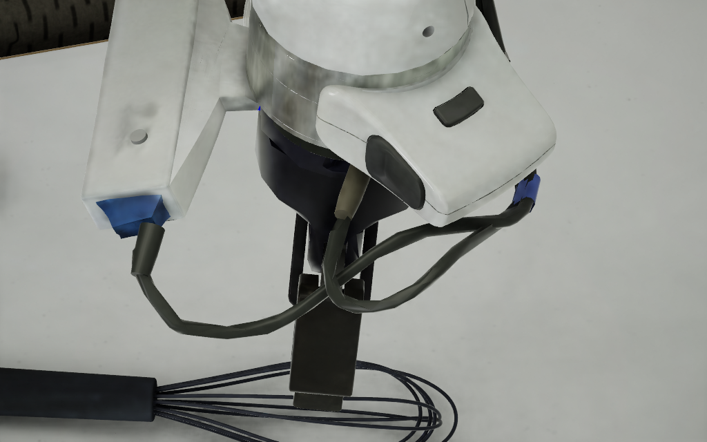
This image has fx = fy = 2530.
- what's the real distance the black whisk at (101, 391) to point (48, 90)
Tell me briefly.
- That's roughly 22 cm.
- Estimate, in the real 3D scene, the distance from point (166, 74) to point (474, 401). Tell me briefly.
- Best guess: 31 cm.
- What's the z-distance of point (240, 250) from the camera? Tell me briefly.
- 130 cm or so.
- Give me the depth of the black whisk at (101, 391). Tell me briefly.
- 120 cm.
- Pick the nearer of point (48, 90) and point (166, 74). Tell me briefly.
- Point (166, 74) sits closer.
